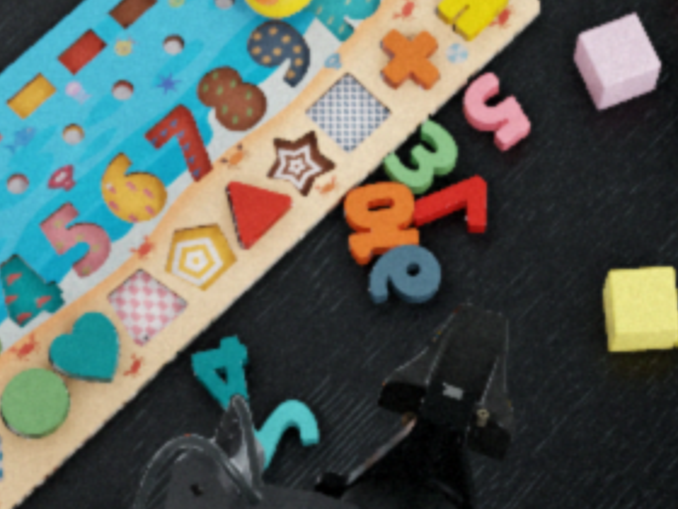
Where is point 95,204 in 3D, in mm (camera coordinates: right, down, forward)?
(-128, -26, 1259)

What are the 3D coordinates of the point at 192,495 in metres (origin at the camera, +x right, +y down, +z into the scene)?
(-0.057, 0.094, 0.931)

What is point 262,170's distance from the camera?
4.148 feet

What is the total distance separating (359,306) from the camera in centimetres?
124.6

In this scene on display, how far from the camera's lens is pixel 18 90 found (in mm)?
1281

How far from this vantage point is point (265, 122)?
1.273m

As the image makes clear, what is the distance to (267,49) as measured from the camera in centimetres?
129.1

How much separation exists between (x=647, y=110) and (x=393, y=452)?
1.344 ft

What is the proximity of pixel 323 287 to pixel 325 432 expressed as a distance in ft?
0.258

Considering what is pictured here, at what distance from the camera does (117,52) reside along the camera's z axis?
128.7cm

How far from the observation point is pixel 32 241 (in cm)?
125.4

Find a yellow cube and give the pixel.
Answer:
[630, 321]

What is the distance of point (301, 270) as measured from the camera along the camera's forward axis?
4.111 ft
